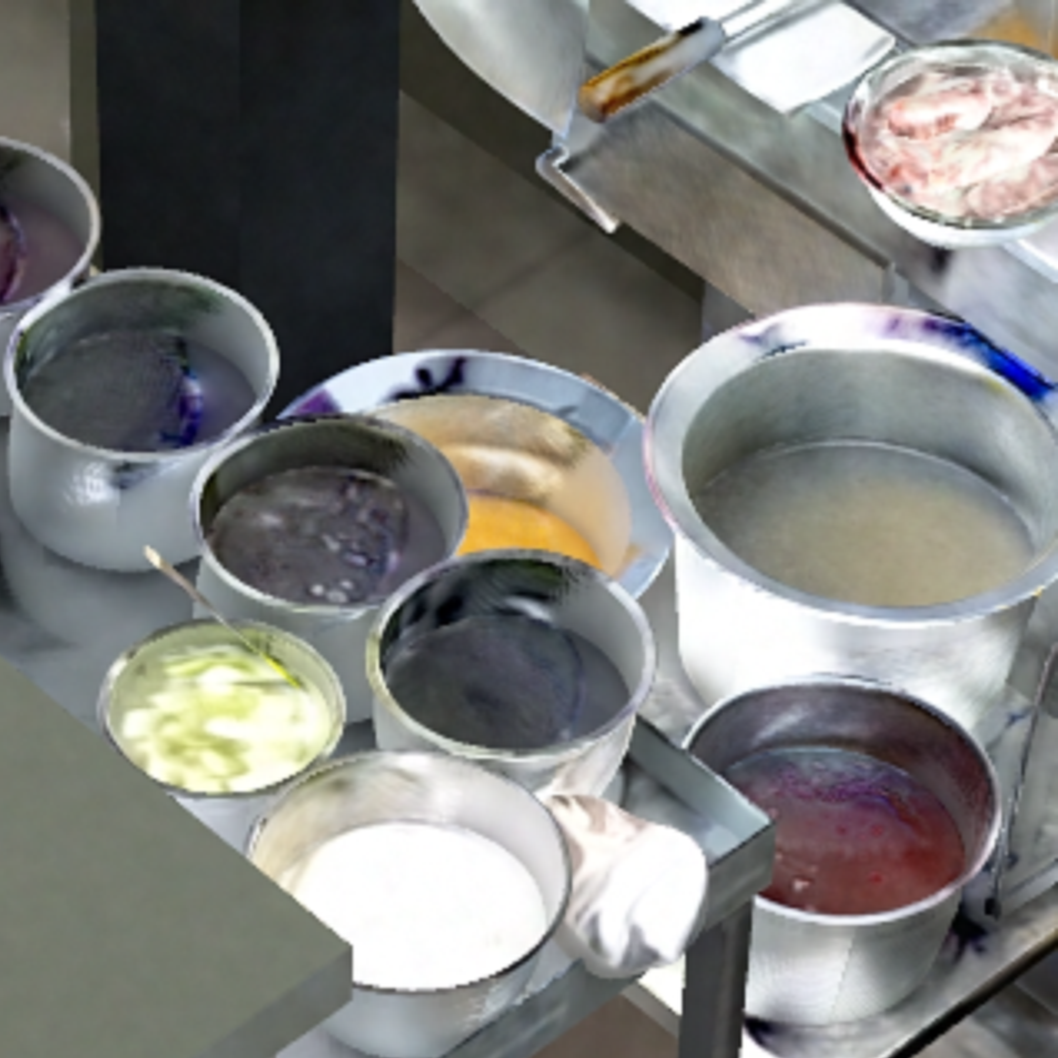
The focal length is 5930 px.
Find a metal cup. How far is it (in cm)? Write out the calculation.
Pixel: (78, 387)
Endpoints: (76, 561), (173, 269)
Apparent span = √((173 − 76)² + (561 − 269)²) = 308 px
True span ≈ 18.7 cm
Distance = focal length × true span / apparent span = 5930 × 18.7 / 308 = 360.0 cm
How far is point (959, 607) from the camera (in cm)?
364.6
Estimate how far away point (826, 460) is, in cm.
386.1
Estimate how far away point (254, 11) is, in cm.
371.7
